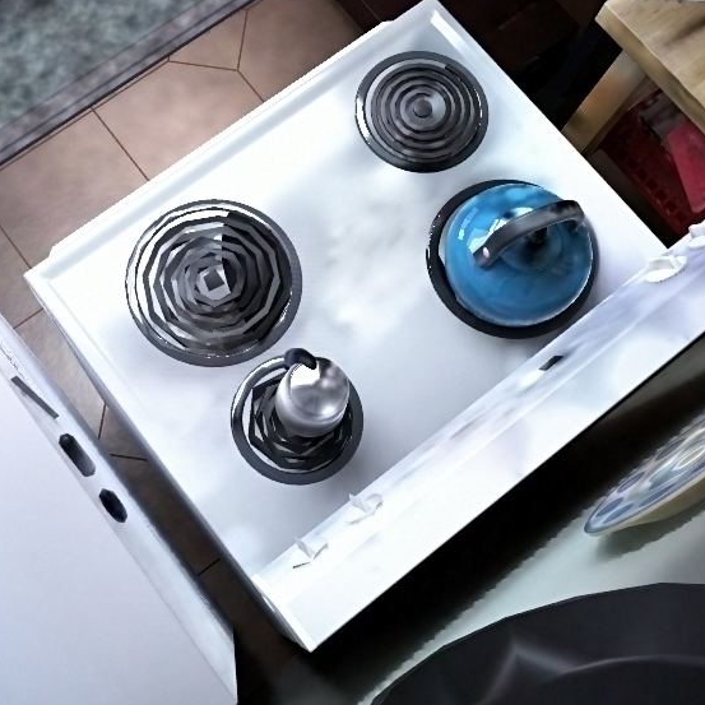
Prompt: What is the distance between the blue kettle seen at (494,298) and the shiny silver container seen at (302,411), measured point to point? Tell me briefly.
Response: Straight line: 0.31 meters.

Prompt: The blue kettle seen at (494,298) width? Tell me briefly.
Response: Looks like 0.20 meters.

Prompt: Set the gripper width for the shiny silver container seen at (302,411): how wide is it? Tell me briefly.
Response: The shiny silver container seen at (302,411): about 0.09 meters.

